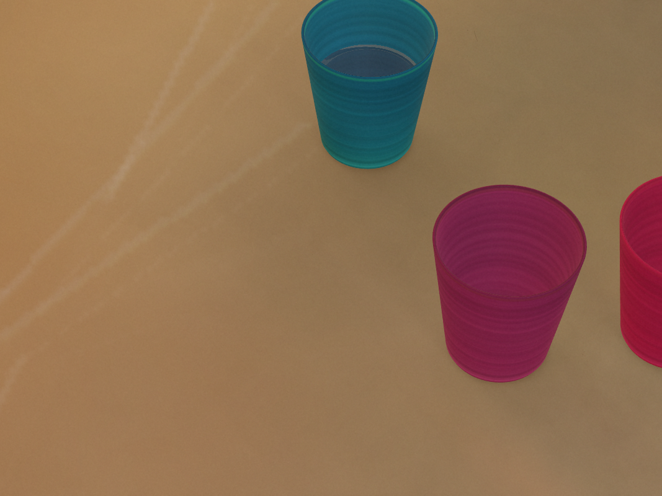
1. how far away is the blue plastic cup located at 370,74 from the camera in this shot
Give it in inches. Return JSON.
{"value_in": 37.6}
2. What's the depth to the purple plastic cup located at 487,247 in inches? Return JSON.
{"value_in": 34.3}
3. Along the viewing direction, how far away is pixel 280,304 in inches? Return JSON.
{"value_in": 35.5}
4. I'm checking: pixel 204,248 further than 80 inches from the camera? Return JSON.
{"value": false}
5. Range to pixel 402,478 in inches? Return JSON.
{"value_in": 32.5}
